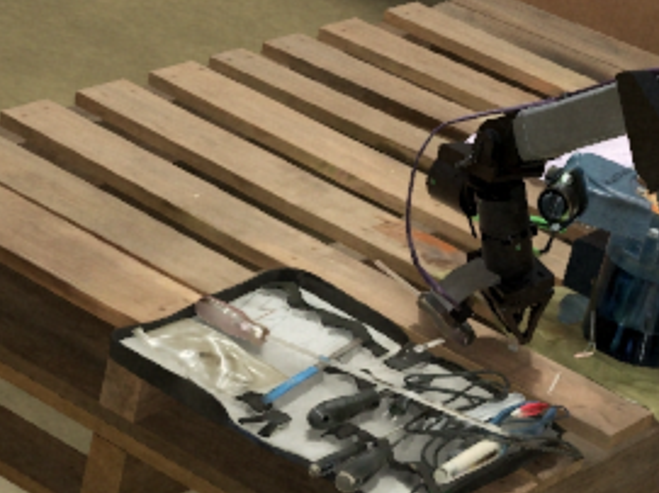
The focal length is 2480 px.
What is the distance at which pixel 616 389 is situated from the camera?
9.296 feet

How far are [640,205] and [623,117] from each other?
31.0 cm

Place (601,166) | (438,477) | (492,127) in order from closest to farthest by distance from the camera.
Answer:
(438,477)
(492,127)
(601,166)

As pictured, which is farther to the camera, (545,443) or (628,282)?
(628,282)

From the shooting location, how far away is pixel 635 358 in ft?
9.38

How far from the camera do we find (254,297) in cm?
279.4

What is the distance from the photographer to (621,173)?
2.88 m

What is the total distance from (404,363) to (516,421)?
16.1cm

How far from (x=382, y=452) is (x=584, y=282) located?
0.50m

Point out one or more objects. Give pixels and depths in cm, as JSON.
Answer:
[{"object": "clear plastic bag", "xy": [212, 350], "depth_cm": 263.2}]

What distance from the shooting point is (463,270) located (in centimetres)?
279.1

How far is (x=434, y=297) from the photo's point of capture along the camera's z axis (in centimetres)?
279.4

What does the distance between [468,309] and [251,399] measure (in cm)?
31.0

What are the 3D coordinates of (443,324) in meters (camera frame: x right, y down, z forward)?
(0.131, 0.089, 2.833)

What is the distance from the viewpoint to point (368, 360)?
2.71 meters

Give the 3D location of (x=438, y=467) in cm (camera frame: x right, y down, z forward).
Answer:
(11.2, 22.7, 254.2)

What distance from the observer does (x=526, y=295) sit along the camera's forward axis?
2755mm

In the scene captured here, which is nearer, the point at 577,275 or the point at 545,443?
the point at 545,443
